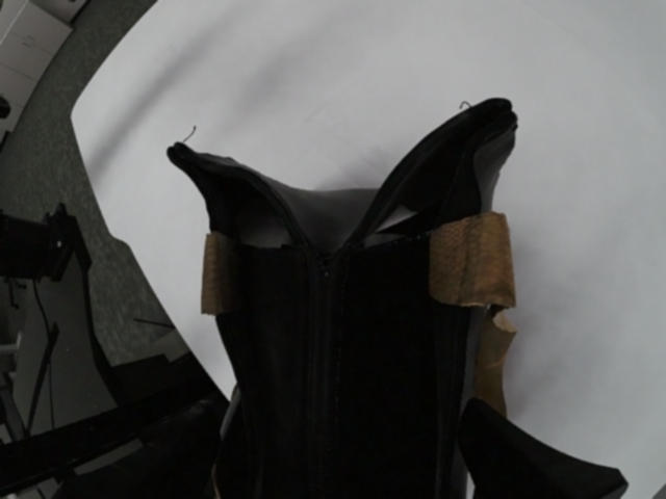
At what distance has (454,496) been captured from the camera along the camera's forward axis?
11.6 cm

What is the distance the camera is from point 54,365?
1.268 ft

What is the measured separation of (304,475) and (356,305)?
62 mm

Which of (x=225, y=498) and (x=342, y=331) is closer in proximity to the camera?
(x=342, y=331)

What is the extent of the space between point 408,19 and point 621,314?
38.3 centimetres

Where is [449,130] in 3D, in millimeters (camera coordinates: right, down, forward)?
(31, -32, 74)

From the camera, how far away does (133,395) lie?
0.533m

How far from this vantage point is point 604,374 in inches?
7.59

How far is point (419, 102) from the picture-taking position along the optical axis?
0.853 feet

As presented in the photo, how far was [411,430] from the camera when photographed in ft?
0.285

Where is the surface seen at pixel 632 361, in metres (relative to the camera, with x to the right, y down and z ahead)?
(0.299, 0.112, 0.184)

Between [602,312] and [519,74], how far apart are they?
0.248m

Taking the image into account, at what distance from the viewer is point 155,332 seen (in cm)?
121.8

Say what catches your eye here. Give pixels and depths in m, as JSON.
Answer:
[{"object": "black bag", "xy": [336, 357], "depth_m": 0.081}]

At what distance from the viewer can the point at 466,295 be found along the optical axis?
0.075m

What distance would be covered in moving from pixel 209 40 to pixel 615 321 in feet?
1.954

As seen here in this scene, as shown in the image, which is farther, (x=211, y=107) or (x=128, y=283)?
(x=128, y=283)

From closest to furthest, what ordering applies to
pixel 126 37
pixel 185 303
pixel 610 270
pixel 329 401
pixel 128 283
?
pixel 329 401, pixel 610 270, pixel 185 303, pixel 126 37, pixel 128 283
